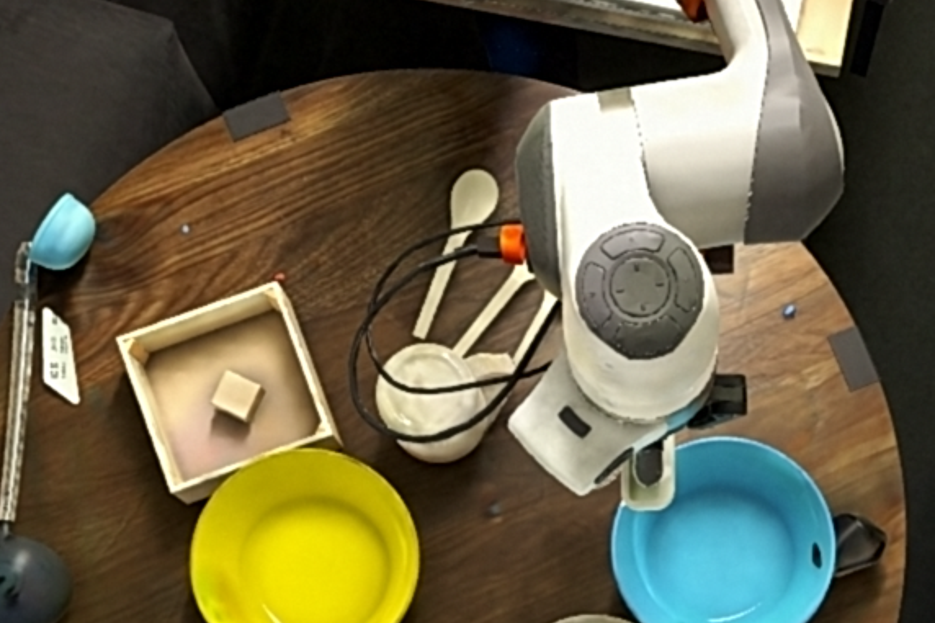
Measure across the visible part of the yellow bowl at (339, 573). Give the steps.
Real size ≈ 17.7 cm
Edge pixels: (189, 560), (420, 560)
Apparent size = 420 - 189 = 231 px
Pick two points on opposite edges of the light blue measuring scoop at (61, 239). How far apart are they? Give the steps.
Real size ≈ 5.7 cm
Edge pixels: (44, 266), (84, 206)
Apparent size = sqrt((84 - 44)^2 + (266 - 206)^2) = 72 px
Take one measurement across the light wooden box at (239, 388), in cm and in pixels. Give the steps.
Real size ≈ 13.6 cm
Edge pixels: (145, 423), (311, 363)
Apparent size = sqrt((311 - 145)^2 + (423 - 363)^2) = 177 px
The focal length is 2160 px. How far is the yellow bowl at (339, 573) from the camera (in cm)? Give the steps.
Depth = focal length * real size / apparent size = 2160 * 17.7 / 231 = 165.5 cm
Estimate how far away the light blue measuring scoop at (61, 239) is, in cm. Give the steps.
Depth = focal length * real size / apparent size = 2160 * 5.7 / 72 = 171.0 cm
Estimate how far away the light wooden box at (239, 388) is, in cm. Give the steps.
Depth = focal length * real size / apparent size = 2160 * 13.6 / 177 = 166.0 cm
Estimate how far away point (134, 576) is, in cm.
172.6
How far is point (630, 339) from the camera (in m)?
1.141
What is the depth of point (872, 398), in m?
1.779
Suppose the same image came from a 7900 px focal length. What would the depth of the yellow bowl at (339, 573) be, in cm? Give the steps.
Depth = focal length * real size / apparent size = 7900 * 17.7 / 231 = 605.3 cm
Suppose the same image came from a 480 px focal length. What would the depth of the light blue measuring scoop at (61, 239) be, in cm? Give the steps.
Depth = focal length * real size / apparent size = 480 * 5.7 / 72 = 38.0 cm
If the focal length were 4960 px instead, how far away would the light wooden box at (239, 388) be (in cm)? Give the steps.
Depth = focal length * real size / apparent size = 4960 * 13.6 / 177 = 381.1 cm
